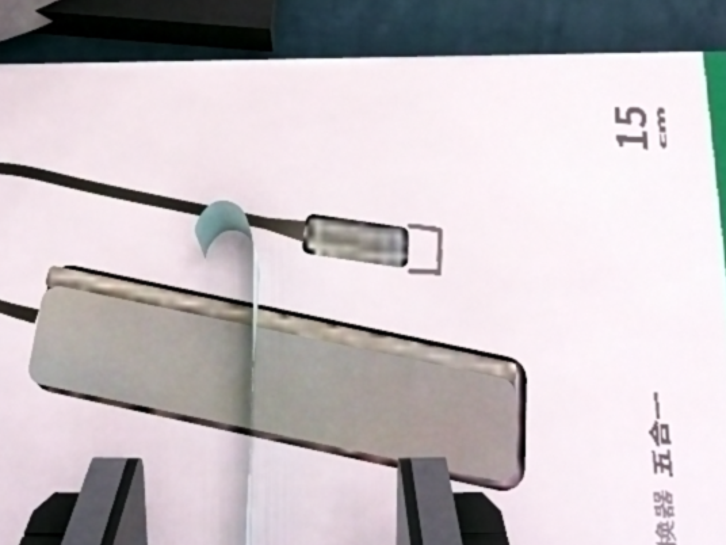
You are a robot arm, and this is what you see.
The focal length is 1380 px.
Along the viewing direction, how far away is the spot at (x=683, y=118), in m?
0.266 meters
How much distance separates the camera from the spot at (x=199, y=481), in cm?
24.8 centimeters
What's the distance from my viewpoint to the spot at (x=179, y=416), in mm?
251 millimeters
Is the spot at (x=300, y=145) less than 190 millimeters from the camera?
No
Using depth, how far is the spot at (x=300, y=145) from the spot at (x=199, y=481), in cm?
6.6 centimeters
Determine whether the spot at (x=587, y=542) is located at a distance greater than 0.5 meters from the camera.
No
